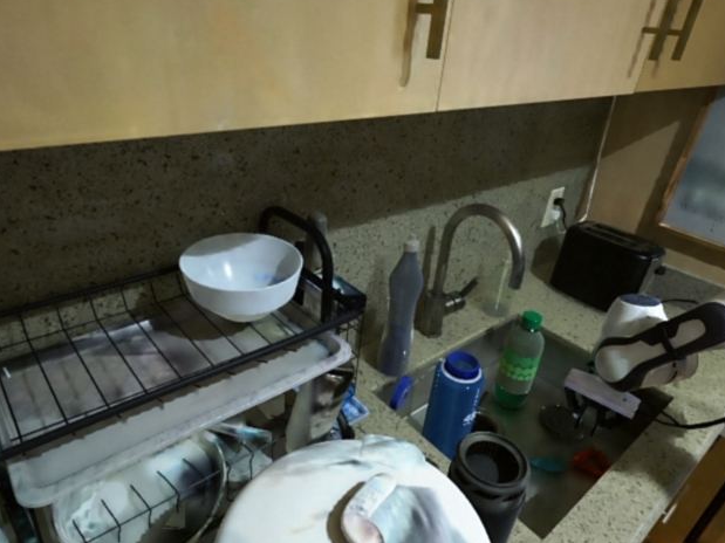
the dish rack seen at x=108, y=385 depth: 550 millimeters
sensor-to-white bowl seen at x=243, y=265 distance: 694 millimeters
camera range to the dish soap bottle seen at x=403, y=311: 926 millimeters
